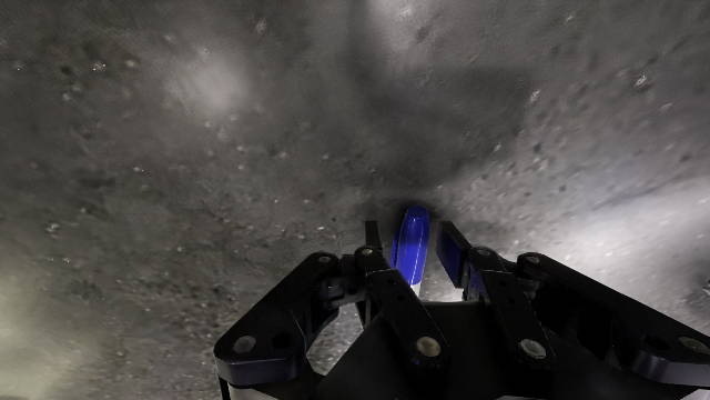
[INFO] point (170, 246) distance from fingertips: 15.3cm
[INFO] point (51, 347) alignment move from the tool axis: 29.0cm left, 12.1cm down
[INFO] L/R offset from the jaws to point (611, 215): 12.6cm right
[INFO] fingertips to point (51, 347) along approach axis: 3.4cm
